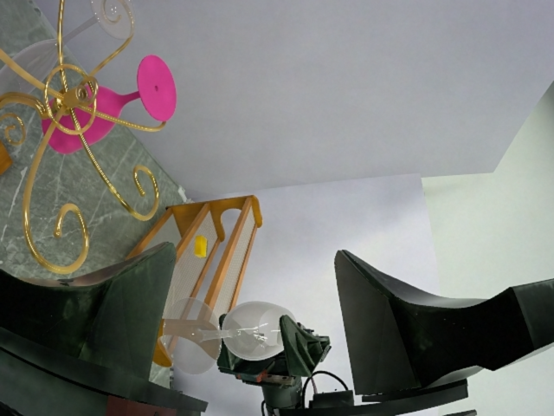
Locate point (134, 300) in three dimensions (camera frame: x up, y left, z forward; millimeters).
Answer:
(-37, 57, 99)

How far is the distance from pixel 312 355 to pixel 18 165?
1.835 ft

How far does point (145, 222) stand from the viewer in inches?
29.17

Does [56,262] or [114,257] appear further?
[114,257]

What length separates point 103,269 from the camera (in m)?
0.092

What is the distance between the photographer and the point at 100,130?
275 millimetres

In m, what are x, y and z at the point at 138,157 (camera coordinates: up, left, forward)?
(0.145, 0.396, 0.729)

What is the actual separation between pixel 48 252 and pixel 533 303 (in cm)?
59.5

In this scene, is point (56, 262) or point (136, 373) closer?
point (136, 373)

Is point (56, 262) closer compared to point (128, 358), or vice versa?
point (128, 358)

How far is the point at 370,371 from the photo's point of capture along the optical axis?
0.093 metres

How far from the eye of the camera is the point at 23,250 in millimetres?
337

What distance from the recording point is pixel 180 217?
86.8 centimetres

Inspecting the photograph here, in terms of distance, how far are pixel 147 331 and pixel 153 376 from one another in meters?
0.730

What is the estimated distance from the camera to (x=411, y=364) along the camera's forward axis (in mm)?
65

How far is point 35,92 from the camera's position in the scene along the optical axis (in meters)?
0.359

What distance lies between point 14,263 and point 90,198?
242 mm
